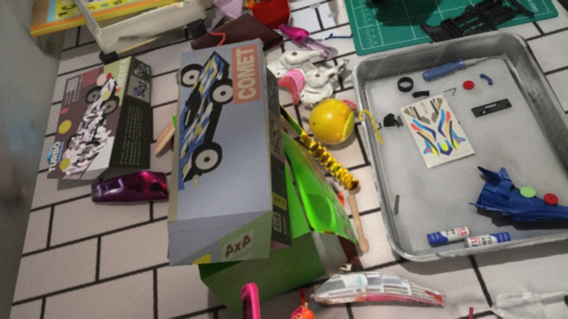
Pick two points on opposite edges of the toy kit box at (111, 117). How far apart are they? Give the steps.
Real span: about 14.7 cm
Opposite edges: (58, 117), (150, 117)
Span in pixels = 150 - 58 = 92 px
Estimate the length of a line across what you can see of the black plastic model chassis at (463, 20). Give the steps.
Real span: about 15.4 cm
Opposite edges: (422, 29), (525, 8)
Span in pixels = sqrt((525 - 422)^2 + (29 - 8)^2) = 105 px
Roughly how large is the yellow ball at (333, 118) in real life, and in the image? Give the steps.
Real span: about 6.0 cm
Opposite edges: (315, 137), (347, 105)
Span in pixels = sqrt((347 - 315)^2 + (137 - 105)^2) = 45 px
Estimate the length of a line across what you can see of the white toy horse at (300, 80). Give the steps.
Real span: about 8.8 cm
Opposite edges: (293, 104), (310, 50)
Span in pixels = sqrt((310 - 293)^2 + (104 - 50)^2) = 57 px
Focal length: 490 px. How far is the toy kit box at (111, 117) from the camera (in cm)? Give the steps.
Distance = focal length * real span / span in pixels = 490 * 14.7 / 92 = 78.3 cm
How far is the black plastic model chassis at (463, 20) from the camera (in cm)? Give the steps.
Distance = focal length * real span / span in pixels = 490 * 15.4 / 105 = 71.9 cm
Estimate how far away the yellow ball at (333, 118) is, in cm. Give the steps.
Distance = focal length * real span / span in pixels = 490 * 6.0 / 45 = 65.3 cm
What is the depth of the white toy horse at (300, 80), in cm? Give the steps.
Distance = focal length * real span / span in pixels = 490 * 8.8 / 57 = 75.6 cm
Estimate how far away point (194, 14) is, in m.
0.847
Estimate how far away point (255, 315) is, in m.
0.421
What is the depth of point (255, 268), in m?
0.514
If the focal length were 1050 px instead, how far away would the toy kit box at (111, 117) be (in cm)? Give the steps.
Distance = focal length * real span / span in pixels = 1050 * 14.7 / 92 = 167.8 cm
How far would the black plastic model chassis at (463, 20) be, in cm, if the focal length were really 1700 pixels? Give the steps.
Distance = focal length * real span / span in pixels = 1700 * 15.4 / 105 = 249.3 cm
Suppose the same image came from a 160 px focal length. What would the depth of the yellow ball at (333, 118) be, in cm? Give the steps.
Distance = focal length * real span / span in pixels = 160 * 6.0 / 45 = 21.3 cm
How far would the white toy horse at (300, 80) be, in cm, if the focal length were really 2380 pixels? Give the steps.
Distance = focal length * real span / span in pixels = 2380 * 8.8 / 57 = 367.4 cm
